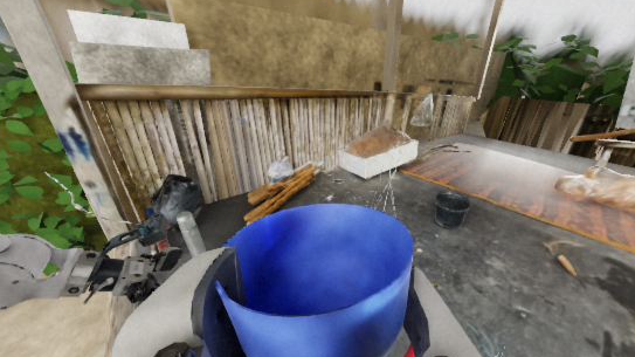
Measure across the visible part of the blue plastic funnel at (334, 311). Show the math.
Physical size ≈ 5.7 cm
Edges: (221, 296), (403, 320)
Size in the image = √((403 − 221)² + (320 − 296)²) = 184 px
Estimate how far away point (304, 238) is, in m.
0.123
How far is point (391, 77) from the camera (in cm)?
165.8
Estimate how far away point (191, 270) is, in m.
0.069
